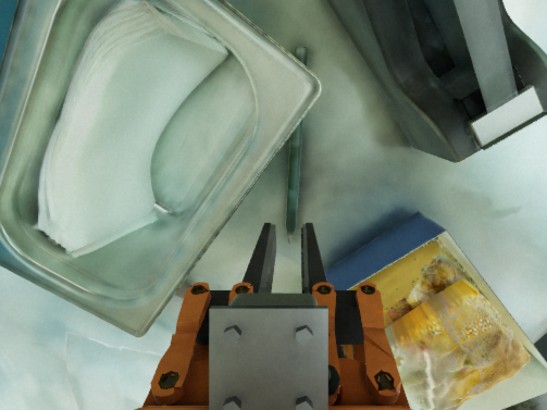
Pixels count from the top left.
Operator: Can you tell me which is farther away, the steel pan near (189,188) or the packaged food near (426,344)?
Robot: The steel pan.
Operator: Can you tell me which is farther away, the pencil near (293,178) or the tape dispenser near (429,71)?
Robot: The pencil.
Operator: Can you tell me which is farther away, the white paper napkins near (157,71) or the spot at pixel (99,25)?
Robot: The white paper napkins near (157,71).
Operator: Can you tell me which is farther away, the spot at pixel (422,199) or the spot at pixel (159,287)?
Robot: The spot at pixel (422,199).
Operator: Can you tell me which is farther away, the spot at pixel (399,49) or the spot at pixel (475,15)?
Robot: The spot at pixel (399,49).
